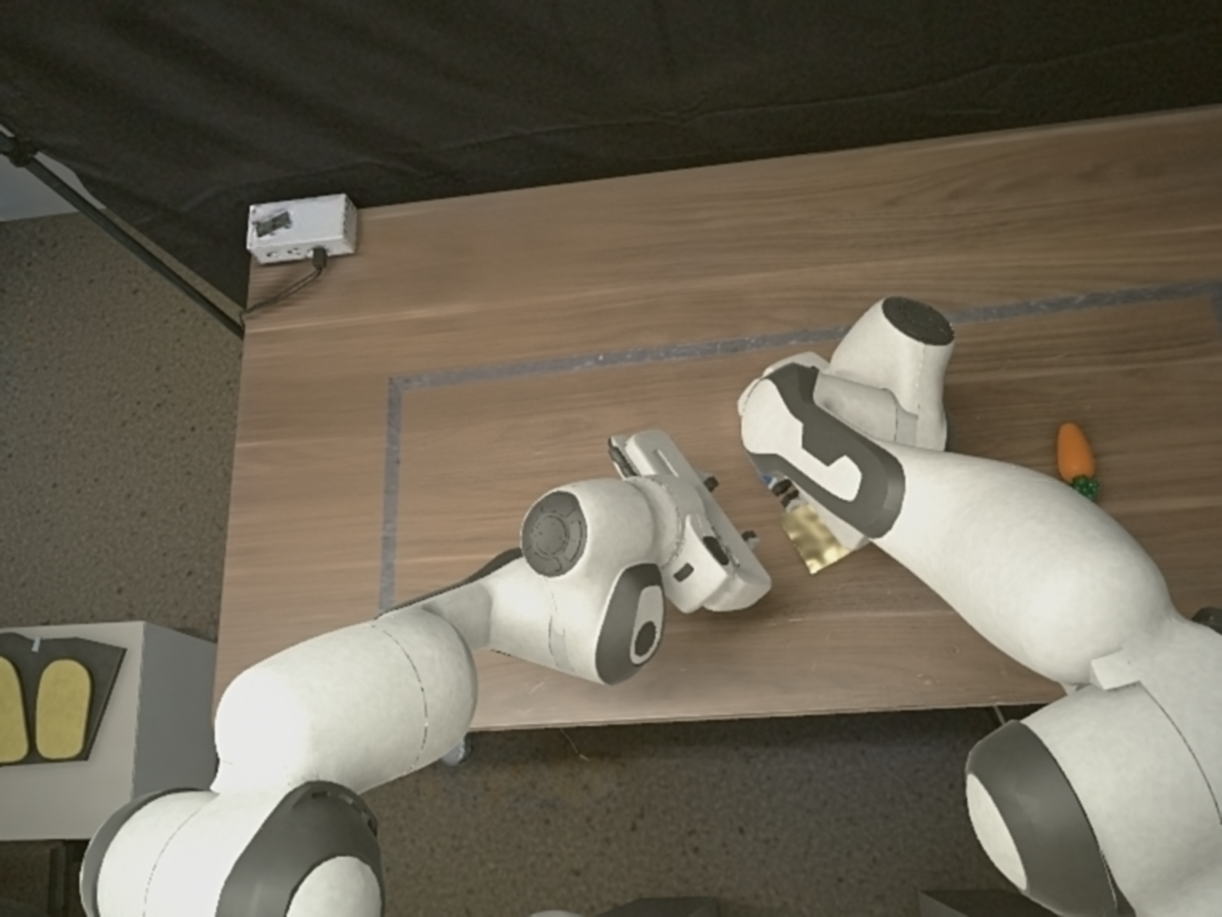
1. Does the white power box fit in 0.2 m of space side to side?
Yep.
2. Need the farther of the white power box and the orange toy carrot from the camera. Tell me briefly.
The white power box is more distant.
